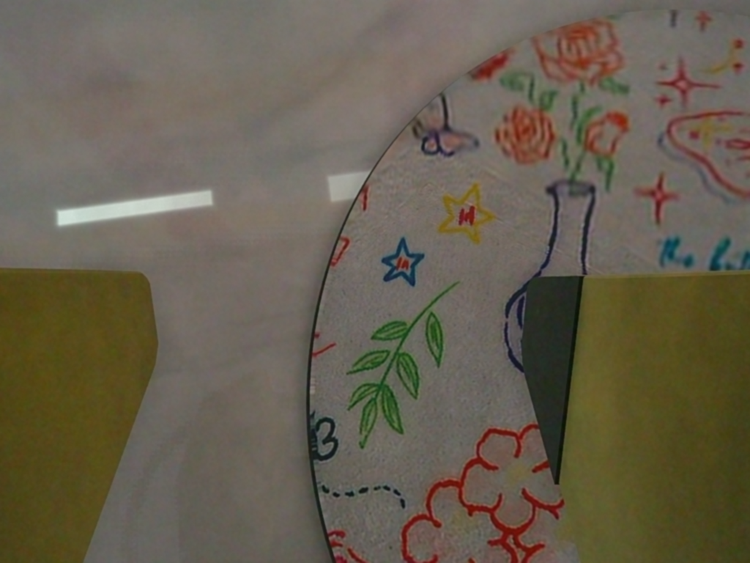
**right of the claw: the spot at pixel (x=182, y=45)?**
no

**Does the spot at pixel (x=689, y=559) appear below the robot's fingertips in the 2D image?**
Yes.

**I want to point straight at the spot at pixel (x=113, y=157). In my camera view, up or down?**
The gripper should go up.

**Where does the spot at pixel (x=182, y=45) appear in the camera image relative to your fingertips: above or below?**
In the camera image, the spot at pixel (x=182, y=45) is above the fingertips.

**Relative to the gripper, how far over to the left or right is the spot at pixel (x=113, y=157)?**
It comes to 2.3 inches left.

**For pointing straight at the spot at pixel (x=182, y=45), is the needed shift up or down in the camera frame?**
Nudge it up.

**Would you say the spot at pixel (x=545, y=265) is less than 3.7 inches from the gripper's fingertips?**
yes

